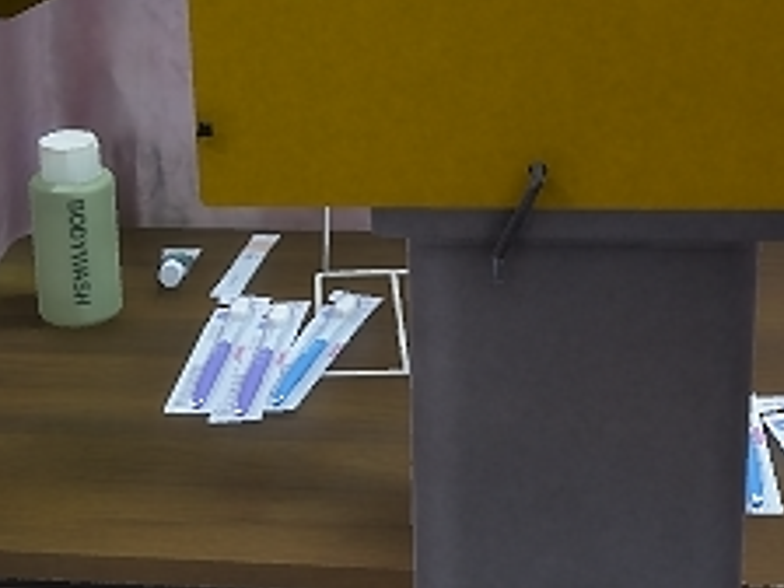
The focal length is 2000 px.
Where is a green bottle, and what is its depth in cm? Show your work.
Location: (71, 215)
Endpoints: (71, 186), (81, 324)
Size in the image = √((81 − 71)² + (324 − 186)²) = 138 px
Physical size ≈ 12.1 cm
Distance = focal length × physical size ÷ size in the image = 2000 × 12.1 ÷ 138 = 175.4 cm
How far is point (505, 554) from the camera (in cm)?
87.9
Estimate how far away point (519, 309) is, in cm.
83.2
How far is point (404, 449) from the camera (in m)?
1.437
